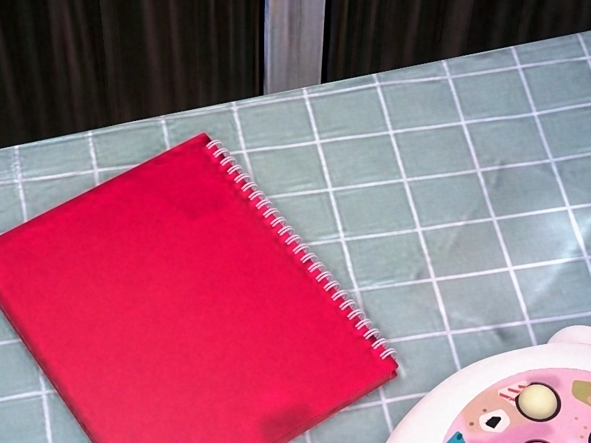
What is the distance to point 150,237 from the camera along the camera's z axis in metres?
0.988

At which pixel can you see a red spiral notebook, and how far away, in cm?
(111, 271), 97.3 cm

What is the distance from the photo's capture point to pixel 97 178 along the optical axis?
102.8 cm

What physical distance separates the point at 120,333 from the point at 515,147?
0.285 metres

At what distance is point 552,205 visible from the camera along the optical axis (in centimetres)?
102.4

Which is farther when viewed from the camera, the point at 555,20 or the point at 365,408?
the point at 555,20

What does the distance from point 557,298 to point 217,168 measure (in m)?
0.222

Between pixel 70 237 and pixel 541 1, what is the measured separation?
695mm

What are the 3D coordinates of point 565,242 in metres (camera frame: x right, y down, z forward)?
(0.165, 0.013, 1.008)

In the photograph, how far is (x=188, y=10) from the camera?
1.502 metres

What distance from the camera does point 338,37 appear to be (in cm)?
158.9

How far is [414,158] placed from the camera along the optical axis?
104.3 centimetres

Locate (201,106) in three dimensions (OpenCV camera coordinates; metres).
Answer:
(-0.092, -0.113, 1.614)

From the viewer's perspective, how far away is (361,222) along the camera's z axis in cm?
101.2

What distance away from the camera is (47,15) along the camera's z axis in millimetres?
1430

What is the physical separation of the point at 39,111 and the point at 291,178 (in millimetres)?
548

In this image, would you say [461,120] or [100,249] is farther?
[461,120]

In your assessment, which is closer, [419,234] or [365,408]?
[365,408]
